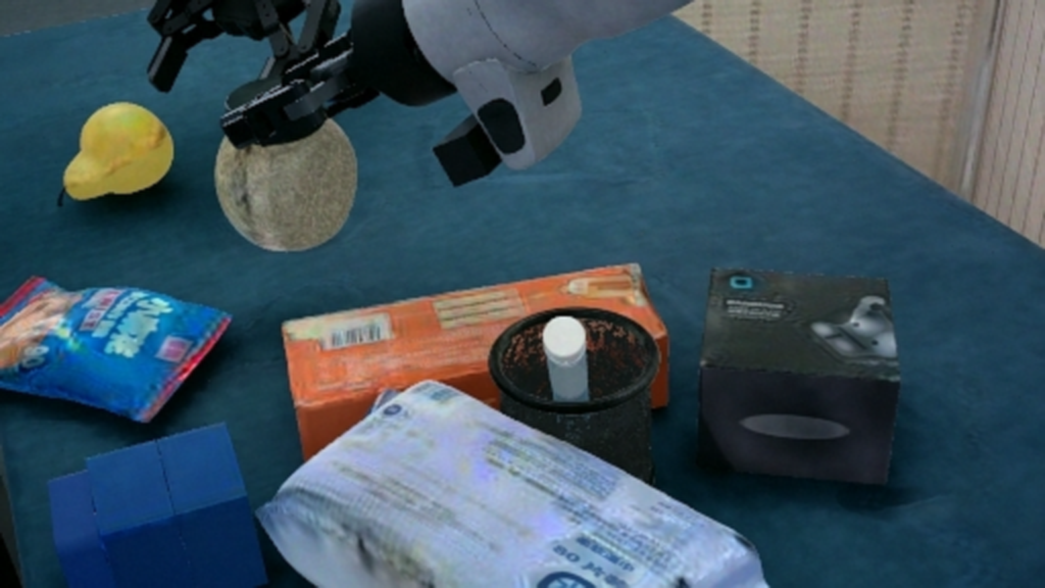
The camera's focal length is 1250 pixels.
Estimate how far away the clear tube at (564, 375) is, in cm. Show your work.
Actual size: about 1.9 cm
Edges: (549, 377), (587, 373)
Size in pixels = sqrt((587 - 549)^2 + (377 - 373)^2) = 38 px
Distance = focal length * actual size / size in pixels = 1250 * 1.9 / 38 = 62.5 cm
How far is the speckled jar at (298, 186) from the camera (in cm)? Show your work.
Actual size: about 9.1 cm
Edges: (218, 200), (356, 177)
Size in pixels = sqrt((356 - 218)^2 + (200 - 177)^2) = 140 px
Distance = focal length * actual size / size in pixels = 1250 * 9.1 / 140 = 81.2 cm
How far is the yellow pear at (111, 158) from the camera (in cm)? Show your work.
Actual size: about 6.9 cm
Edges: (103, 108), (118, 193)
Size in pixels = sqrt((118 - 103)^2 + (193 - 108)^2) = 86 px
Distance = focal length * actual size / size in pixels = 1250 * 6.9 / 86 = 100.3 cm
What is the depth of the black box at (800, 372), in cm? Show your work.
Actual size: about 12.1 cm
Edges: (792, 475), (808, 273)
Size in pixels = sqrt((808 - 792)^2 + (475 - 273)^2) = 203 px
Distance = focal length * actual size / size in pixels = 1250 * 12.1 / 203 = 74.5 cm
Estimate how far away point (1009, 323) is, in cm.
82.0
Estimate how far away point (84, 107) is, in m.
1.185
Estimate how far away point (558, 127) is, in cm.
68.8
